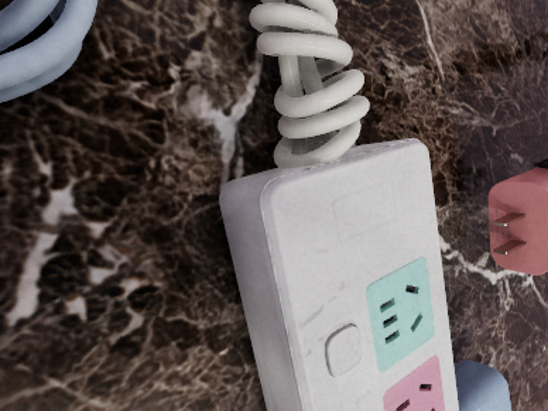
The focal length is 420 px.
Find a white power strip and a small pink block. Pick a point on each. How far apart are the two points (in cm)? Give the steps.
White power strip: at (341, 410), depth ≈ 14.2 cm
Small pink block: at (531, 206), depth ≈ 18.2 cm
Offset in the image plane ≈ 11.3 cm
Depth offset = 18.2 - 14.2 = 4.0 cm
Straight-line distance = sqrt(offset in the image plane^2 + depth offset^2) = sqrt(11.3^2 + 4.0^2) = 12.0 cm
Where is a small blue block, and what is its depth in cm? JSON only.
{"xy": [489, 406], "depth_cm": 20.2}
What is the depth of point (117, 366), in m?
0.130
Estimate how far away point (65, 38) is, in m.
0.103
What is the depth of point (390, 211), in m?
0.149
